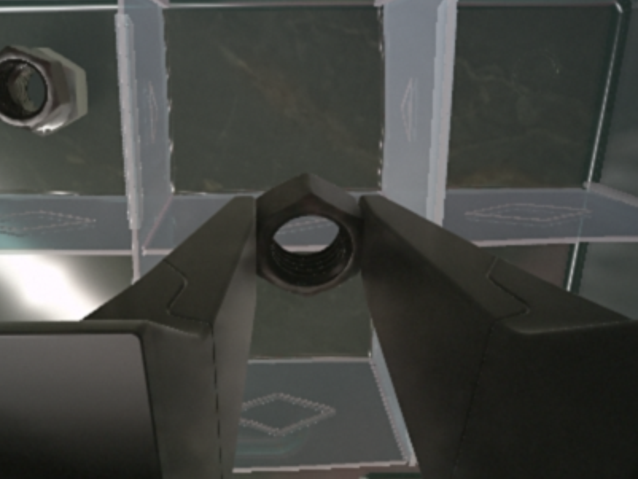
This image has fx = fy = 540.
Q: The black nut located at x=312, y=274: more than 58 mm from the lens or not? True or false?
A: true
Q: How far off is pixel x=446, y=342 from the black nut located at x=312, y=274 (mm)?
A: Around 42 mm.
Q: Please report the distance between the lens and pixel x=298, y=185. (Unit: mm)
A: That's 103 mm.
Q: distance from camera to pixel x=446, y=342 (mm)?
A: That's 72 mm.
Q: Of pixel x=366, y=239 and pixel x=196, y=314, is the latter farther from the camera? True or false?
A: false
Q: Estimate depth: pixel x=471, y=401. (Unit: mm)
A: Depth: 68 mm.
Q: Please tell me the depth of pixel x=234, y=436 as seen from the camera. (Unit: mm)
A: The camera is 81 mm from pixel x=234, y=436.
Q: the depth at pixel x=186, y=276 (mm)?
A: It's roughly 68 mm from the lens.
